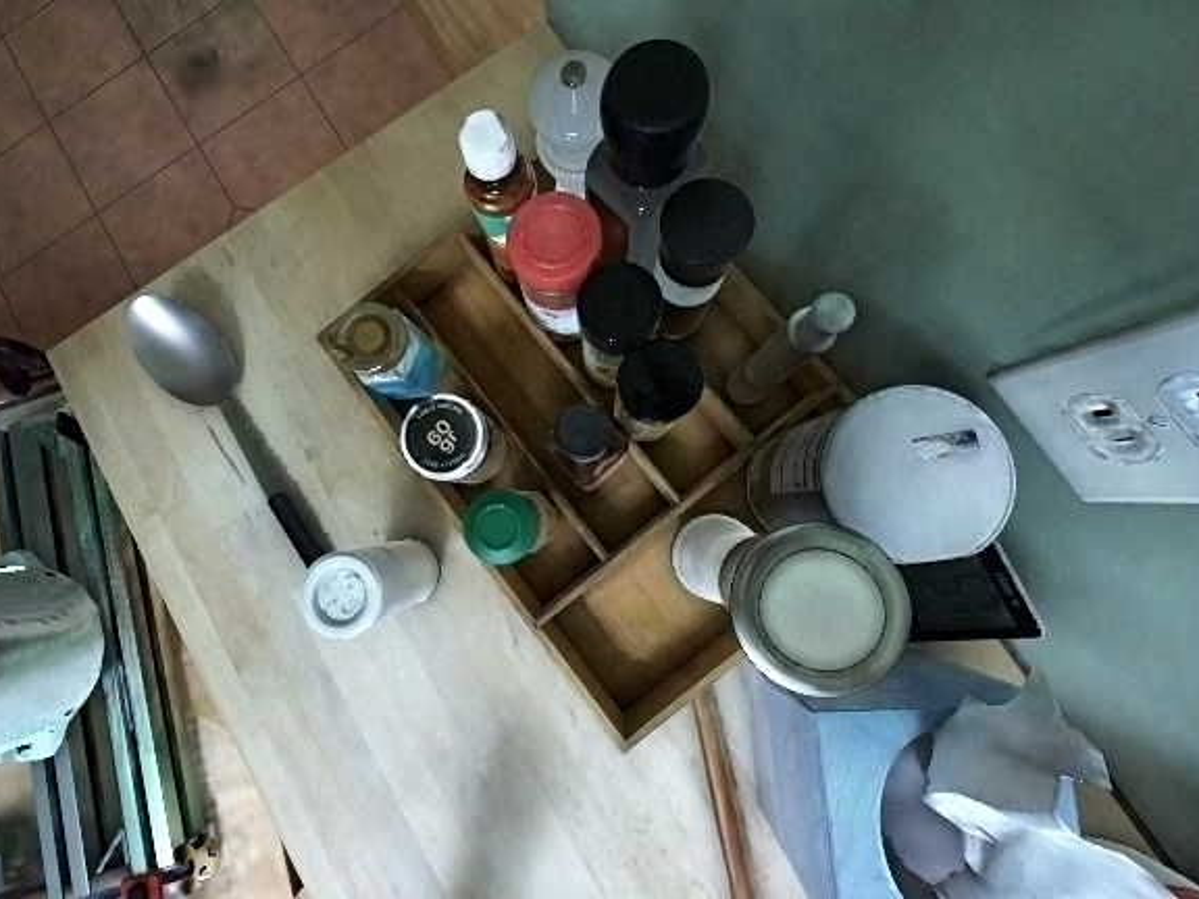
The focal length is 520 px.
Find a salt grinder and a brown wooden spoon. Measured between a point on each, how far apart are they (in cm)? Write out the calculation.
Salt grinder: pixel (687, 564), depth ~ 34.0 cm
Brown wooden spoon: pixel (725, 837), depth ~ 35.8 cm
Difference across the image ~ 19.4 cm
Depth difference = 35.8 - 34.0 = 1.8 cm
Straight-line distance = sqrt(difference across the image**2 + depth difference**2) = sqrt(19.4**2 + 1.8**2) = 19.5 cm
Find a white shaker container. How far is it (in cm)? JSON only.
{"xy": [375, 596], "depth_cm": 29.9}
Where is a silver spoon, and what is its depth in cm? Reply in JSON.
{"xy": [194, 354], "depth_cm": 43.7}
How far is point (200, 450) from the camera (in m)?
0.439
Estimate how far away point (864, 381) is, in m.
0.347
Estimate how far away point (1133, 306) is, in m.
0.183
